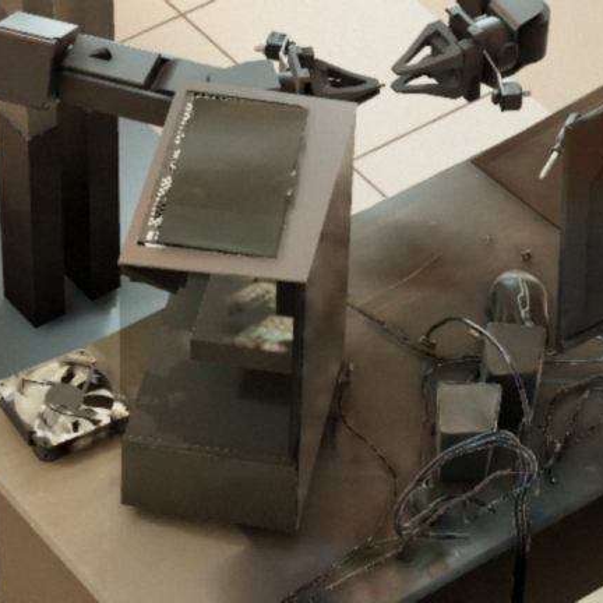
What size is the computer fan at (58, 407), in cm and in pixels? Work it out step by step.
Actual size ≈ 12.5 cm
Opposite edges: (14, 425), (114, 385)
Size in the image = √((114 - 14)² + (425 - 385)²) = 108 px
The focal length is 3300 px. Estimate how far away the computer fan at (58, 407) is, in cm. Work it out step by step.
Distance = focal length · actual size / size in the image = 3300 · 12.5 / 108 = 381.9 cm
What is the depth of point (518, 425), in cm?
377.2
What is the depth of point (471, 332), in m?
3.88
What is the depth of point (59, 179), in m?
4.42
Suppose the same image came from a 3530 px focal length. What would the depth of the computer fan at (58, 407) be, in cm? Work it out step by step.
Distance = focal length · actual size / size in the image = 3530 · 12.5 / 108 = 408.6 cm
